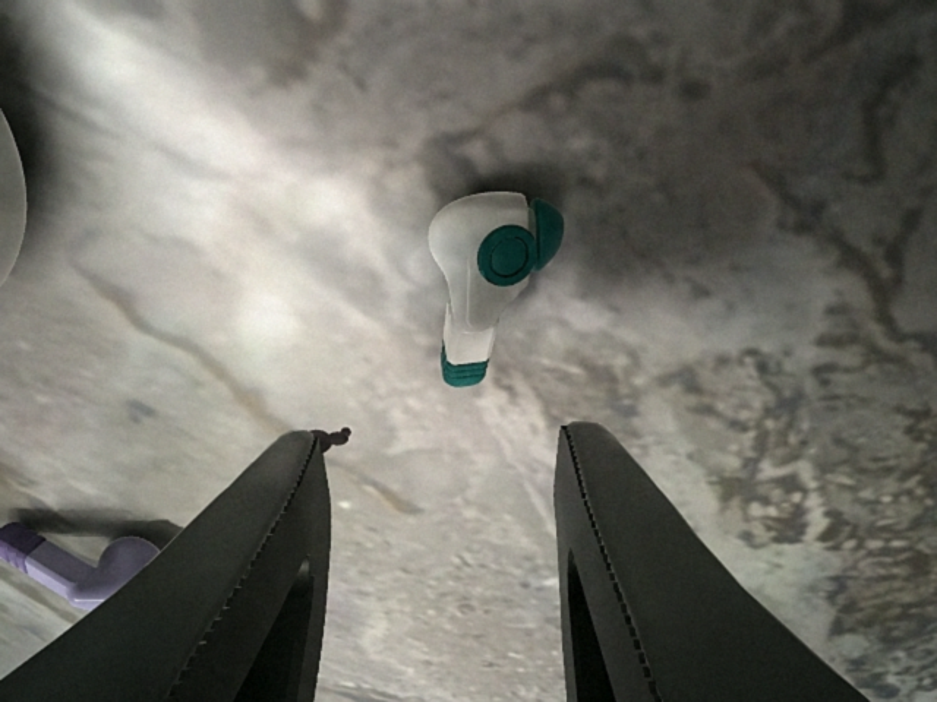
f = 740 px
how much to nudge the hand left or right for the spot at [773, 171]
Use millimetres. 41 millimetres right.
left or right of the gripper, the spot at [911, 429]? Right.
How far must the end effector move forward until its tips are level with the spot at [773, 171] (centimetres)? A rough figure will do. 2 centimetres.
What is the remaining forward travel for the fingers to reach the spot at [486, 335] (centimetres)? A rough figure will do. 1 centimetre.
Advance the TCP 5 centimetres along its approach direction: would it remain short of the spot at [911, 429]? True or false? False.
